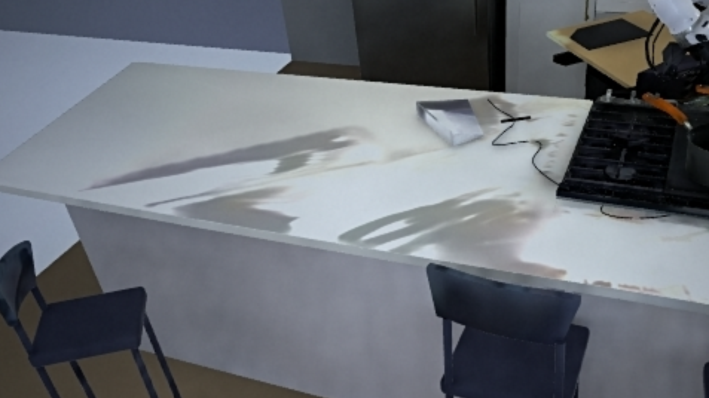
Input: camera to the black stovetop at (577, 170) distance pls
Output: 1.99 metres.
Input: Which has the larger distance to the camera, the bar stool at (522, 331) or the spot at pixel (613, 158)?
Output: The spot at pixel (613, 158).
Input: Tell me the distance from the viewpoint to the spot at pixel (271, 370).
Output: 2.67 metres.
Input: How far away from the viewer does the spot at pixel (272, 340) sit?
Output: 2.56 metres.
